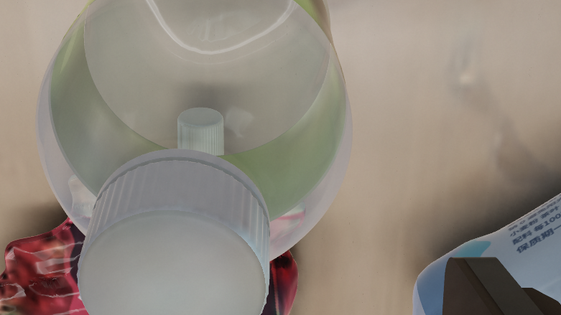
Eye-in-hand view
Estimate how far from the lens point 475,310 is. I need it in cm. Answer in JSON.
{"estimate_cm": 11.7}
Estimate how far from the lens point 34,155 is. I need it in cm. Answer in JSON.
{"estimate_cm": 29.8}
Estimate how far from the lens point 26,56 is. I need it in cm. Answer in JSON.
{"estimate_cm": 28.0}
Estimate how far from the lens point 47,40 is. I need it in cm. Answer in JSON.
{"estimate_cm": 27.7}
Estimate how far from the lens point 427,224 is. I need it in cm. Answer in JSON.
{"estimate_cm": 31.6}
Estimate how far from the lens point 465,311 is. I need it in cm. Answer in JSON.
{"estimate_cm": 12.2}
